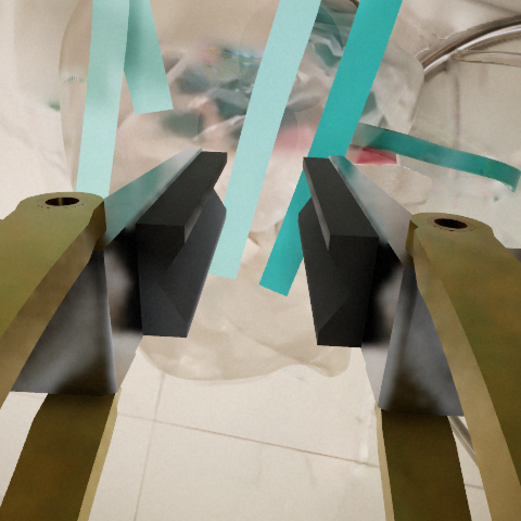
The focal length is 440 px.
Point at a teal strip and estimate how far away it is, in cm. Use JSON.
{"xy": [370, 48], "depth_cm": 17.4}
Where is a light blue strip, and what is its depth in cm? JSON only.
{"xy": [243, 180], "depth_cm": 19.3}
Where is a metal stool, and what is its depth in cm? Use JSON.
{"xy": [465, 43], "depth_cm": 42.9}
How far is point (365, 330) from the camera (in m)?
0.072
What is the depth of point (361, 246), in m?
0.067
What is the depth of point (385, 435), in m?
0.059
